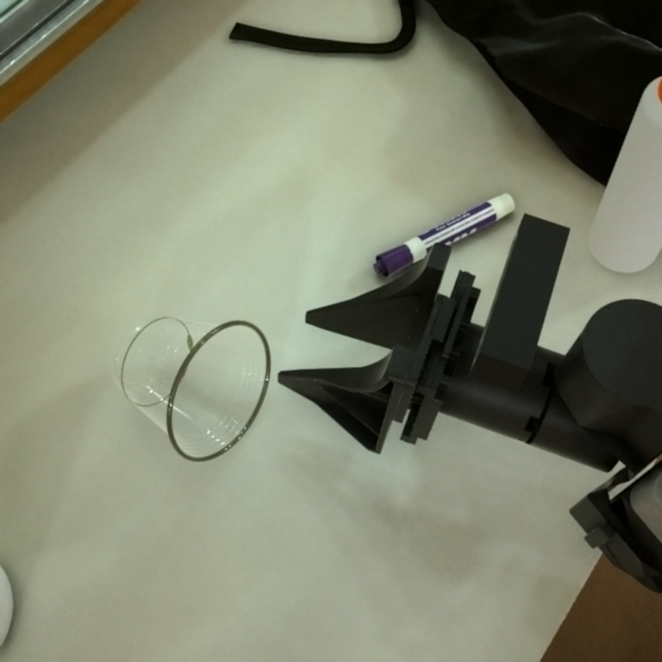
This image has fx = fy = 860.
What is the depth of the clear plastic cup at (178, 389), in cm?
56.9
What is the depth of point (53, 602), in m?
0.538
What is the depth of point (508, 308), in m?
0.420
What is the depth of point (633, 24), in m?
0.712
